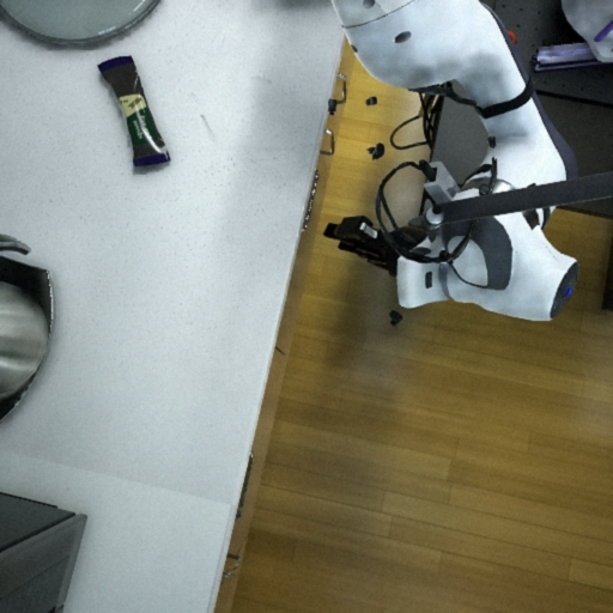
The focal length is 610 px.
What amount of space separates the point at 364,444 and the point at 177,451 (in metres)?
0.909

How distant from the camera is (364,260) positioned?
1668 millimetres

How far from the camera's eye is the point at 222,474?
2.495 ft

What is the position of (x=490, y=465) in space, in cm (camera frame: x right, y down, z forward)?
(47.6, 41.1, 158.3)

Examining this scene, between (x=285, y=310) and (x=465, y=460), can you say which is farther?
(x=465, y=460)

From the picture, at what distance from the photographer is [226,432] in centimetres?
76.7

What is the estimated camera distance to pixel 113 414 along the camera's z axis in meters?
0.775

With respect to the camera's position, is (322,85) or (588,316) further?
(588,316)

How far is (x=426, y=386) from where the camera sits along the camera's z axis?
1.616 m

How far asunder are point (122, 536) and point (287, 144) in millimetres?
544

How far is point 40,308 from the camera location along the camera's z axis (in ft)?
2.547

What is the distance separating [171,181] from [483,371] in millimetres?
1084

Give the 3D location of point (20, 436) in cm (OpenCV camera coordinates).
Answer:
(-36.2, 16.5, 77.5)

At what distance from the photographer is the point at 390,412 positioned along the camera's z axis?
1.609 m

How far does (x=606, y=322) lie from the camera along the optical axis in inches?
63.88

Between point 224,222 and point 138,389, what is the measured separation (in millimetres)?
243

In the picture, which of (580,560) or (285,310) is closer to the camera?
(285,310)

